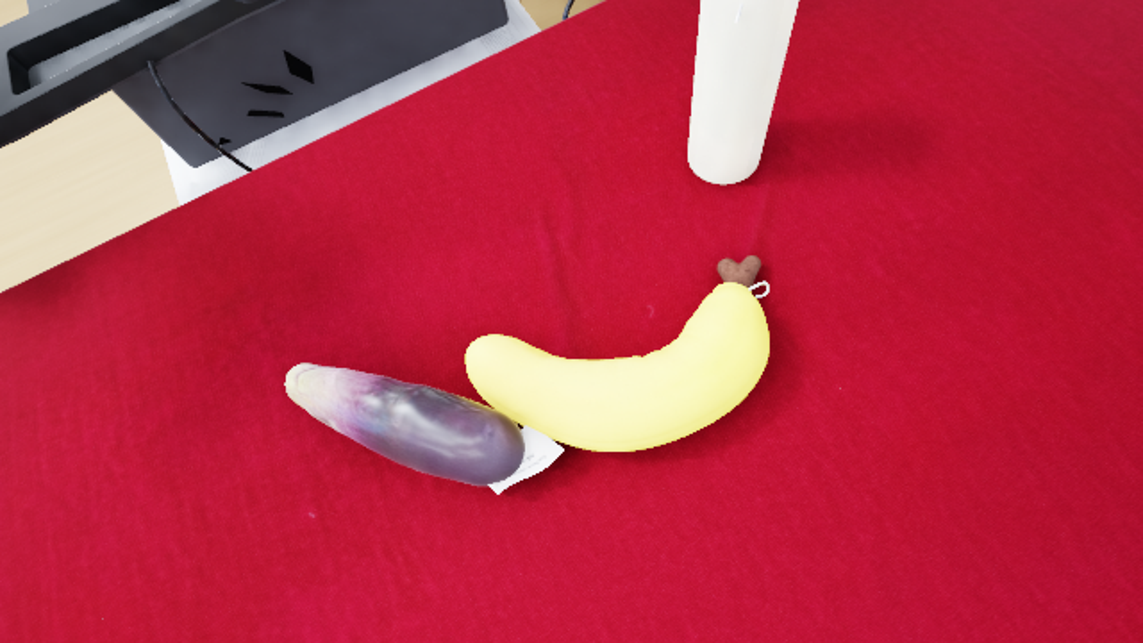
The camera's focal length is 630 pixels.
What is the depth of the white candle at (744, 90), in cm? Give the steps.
Actual size ≈ 4.7 cm
Opposite edges: (693, 86), (774, 93)
Size in pixels = √((774 − 693)² + (93 − 86)²) = 81 px
Distance from the camera = focal length × actual size / size in pixels = 630 × 4.7 / 81 = 36.6 cm
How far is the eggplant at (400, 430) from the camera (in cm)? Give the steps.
Actual size ≈ 4.5 cm
Opposite edges: (391, 460), (415, 384)
Size in pixels = √((415 − 391)² + (460 − 384)²) = 80 px
Distance from the camera = focal length × actual size / size in pixels = 630 × 4.5 / 80 = 35.4 cm
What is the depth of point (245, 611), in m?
0.345
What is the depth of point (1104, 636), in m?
0.297
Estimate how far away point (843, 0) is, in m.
0.488
